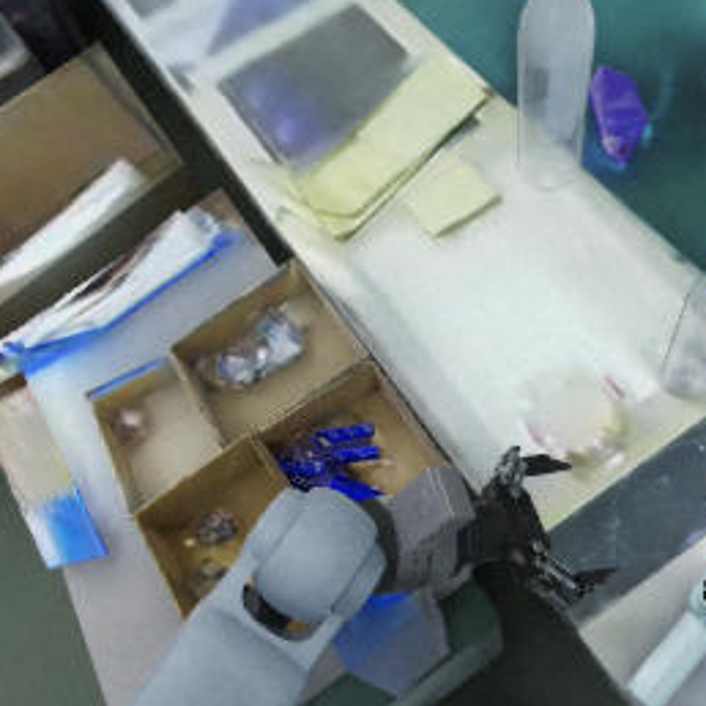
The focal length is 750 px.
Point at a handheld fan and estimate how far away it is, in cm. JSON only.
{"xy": [663, 671], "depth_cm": 70.1}
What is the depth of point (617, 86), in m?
1.074
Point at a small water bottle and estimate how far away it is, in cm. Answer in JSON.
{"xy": [696, 335], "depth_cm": 73.1}
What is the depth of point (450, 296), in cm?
96.6
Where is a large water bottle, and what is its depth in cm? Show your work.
Position in the image: (559, 86)
Endpoints: (517, 68), (591, 68)
Size in pixels = 591 - 517 = 74 px
Real size ≈ 8.3 cm
Distance = focal length · real size / size in pixels = 750 · 8.3 / 74 = 84.1 cm
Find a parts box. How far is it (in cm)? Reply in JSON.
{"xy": [247, 480], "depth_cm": 92.9}
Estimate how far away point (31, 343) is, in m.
1.062
